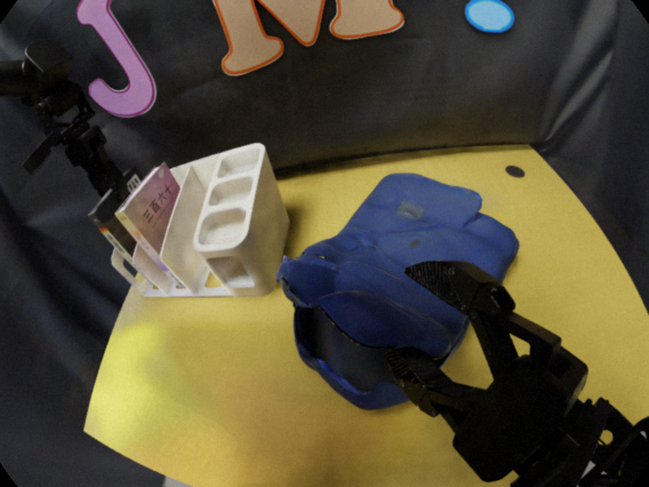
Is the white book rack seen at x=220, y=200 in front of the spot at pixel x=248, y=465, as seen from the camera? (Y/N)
N.
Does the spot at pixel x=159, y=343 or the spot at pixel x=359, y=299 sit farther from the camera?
The spot at pixel x=159, y=343.
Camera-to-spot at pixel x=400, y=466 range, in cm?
About 25.1 cm.
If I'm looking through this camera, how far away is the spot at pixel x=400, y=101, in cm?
About 53.3 cm.
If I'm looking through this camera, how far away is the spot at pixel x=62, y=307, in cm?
About 54.4 cm.
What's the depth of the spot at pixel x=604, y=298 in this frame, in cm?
About 29.6 cm.
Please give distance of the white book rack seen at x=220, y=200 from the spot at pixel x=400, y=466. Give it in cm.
About 52.6 cm.
